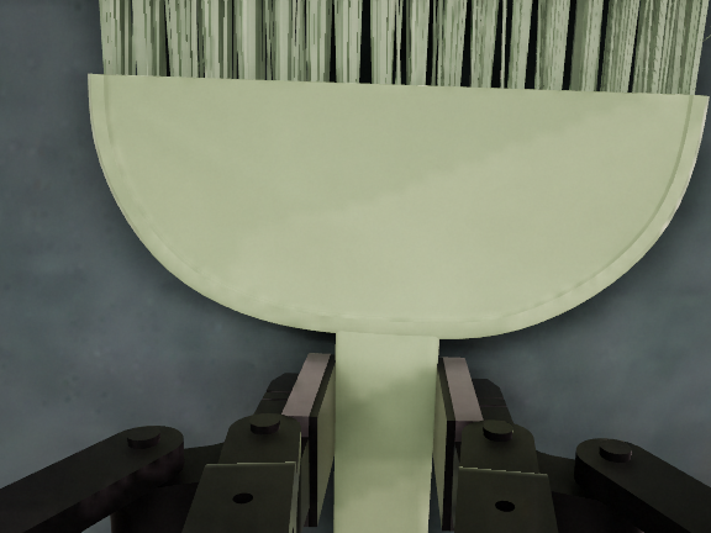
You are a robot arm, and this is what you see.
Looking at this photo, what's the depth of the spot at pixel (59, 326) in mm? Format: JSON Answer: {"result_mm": 173}
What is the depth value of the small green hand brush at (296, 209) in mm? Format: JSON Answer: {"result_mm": 141}
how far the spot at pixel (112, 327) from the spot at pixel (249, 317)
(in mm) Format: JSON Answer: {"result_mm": 34}
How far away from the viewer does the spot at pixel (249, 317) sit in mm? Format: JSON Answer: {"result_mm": 169}
